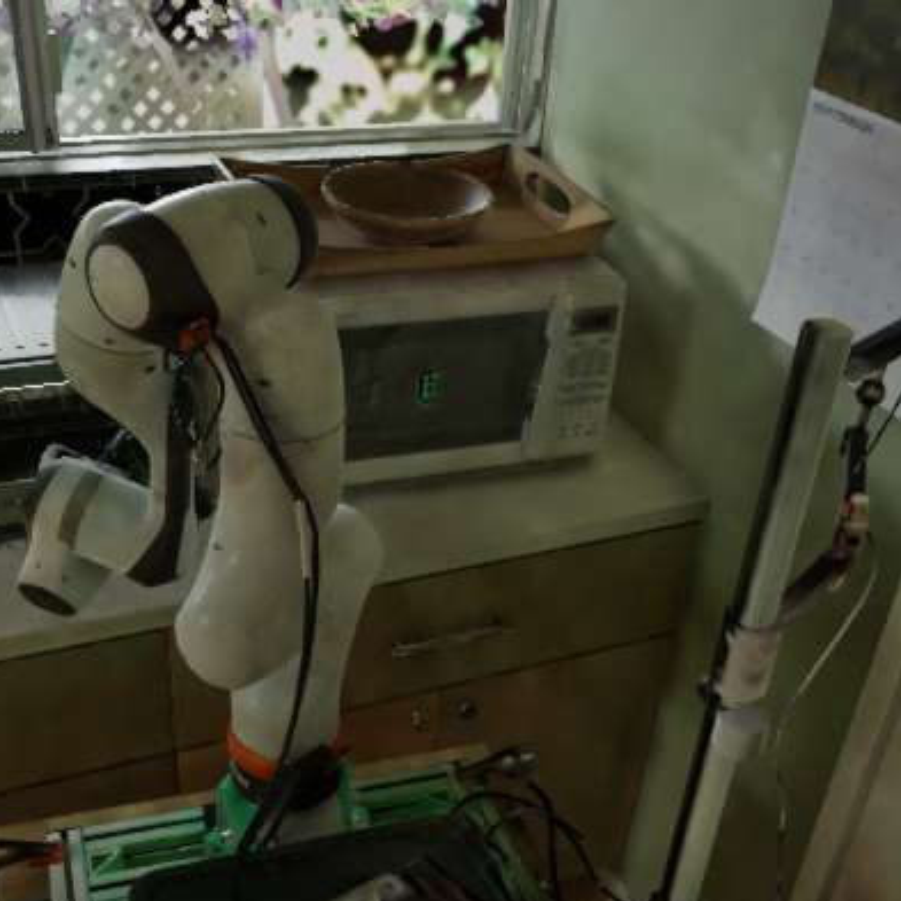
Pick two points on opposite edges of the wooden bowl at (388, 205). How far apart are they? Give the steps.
True span: about 23.7 cm
Edges: (321, 192), (488, 212)
Apparent span = sqrt((488 - 321)^2 + (212 - 192)^2) = 168 px
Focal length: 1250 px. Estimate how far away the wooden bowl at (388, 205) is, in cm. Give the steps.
Depth = focal length * true span / apparent span = 1250 * 23.7 / 168 = 176.3 cm
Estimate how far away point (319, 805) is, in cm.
129.9
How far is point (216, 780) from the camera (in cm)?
178.5
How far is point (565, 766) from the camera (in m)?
2.118
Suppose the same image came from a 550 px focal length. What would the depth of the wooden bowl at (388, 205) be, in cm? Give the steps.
Depth = focal length * true span / apparent span = 550 * 23.7 / 168 = 77.6 cm
